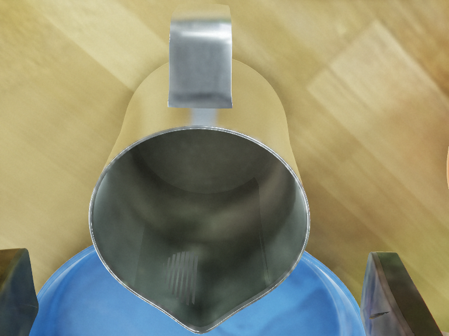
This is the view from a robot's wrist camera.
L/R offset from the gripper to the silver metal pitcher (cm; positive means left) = 0.7
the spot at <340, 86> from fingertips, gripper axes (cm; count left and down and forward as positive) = [-5.8, -1.8, 9.5]
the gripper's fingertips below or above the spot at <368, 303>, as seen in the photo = above
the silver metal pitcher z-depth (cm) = 23.1
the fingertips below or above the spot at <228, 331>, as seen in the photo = above
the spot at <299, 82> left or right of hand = right
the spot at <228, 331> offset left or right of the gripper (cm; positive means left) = -0.9
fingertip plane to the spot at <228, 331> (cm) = 9.0
